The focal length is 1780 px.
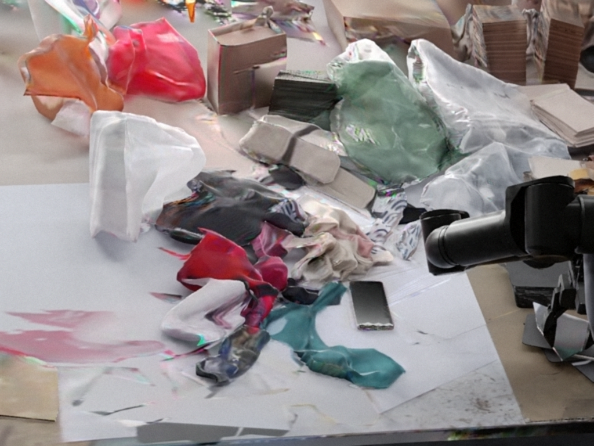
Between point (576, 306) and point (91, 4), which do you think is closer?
point (576, 306)

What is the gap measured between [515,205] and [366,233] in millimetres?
914

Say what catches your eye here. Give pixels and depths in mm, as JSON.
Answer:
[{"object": "white plastic sack", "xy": [123, 164], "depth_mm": 3784}, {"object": "black phone", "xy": [365, 303], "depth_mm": 3822}, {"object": "orange bag", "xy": [73, 75], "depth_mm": 4286}, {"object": "green plastic bag", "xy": [385, 137], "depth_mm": 4200}, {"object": "crumpled cloth scrap", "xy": [242, 360], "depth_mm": 3634}, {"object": "red bag", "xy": [158, 72], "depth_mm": 4473}]

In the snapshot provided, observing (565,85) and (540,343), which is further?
(565,85)

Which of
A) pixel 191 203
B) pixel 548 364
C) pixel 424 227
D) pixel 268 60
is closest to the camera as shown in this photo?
pixel 424 227

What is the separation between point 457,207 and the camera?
13.261ft

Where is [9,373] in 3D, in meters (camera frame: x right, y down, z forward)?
(-0.577, 0.302, 3.568)

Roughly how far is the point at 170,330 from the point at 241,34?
1039 millimetres

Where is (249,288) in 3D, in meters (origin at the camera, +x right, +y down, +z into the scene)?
(-0.100, 0.139, 3.747)

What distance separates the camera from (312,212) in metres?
3.986

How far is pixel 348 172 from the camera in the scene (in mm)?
4177

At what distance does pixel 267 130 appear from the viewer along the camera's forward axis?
425.6 centimetres

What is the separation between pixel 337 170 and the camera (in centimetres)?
415.9

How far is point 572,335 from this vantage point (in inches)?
146.04

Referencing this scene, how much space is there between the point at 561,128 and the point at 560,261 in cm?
124.2

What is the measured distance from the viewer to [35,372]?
3576 millimetres

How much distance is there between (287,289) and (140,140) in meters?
0.457

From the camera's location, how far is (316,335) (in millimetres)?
3731
